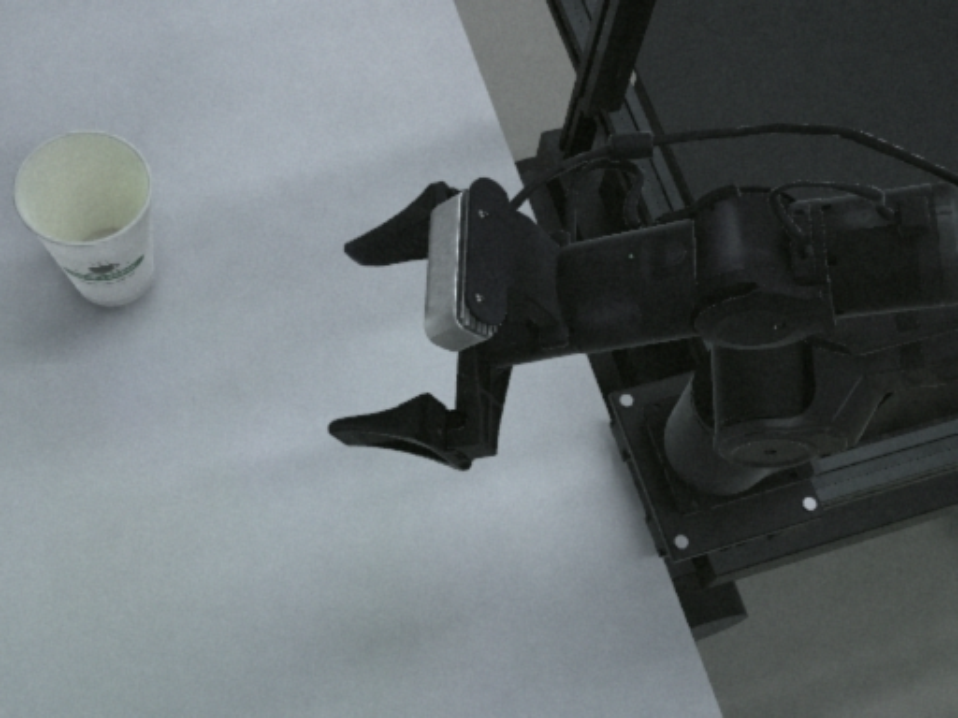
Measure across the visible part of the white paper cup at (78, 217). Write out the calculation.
True size ≈ 8.0 cm
Edges: (21, 217), (151, 217)
Size in the image = 151 - 21 = 130 px
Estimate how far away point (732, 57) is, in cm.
104.5
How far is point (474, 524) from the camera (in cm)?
86.6
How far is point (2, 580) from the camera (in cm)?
82.2
